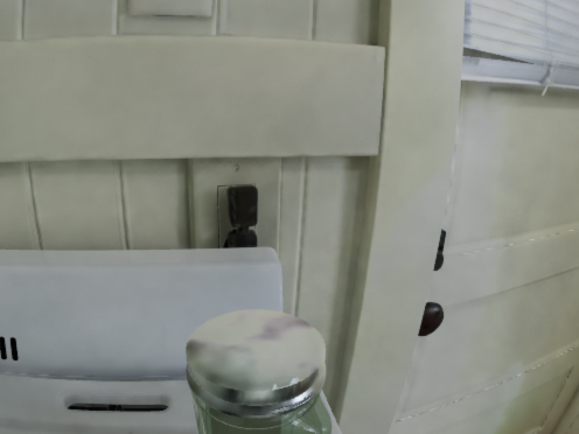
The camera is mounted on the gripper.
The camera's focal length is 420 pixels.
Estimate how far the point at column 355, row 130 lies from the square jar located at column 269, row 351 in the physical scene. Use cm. 27.6
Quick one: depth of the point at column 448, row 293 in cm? 65.4
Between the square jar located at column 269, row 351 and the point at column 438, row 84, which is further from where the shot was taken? point at column 438, row 84
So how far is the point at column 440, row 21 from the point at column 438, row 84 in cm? 6.1
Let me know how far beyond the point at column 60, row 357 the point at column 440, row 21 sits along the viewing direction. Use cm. 5.1
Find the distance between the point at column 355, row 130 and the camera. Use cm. 35.9
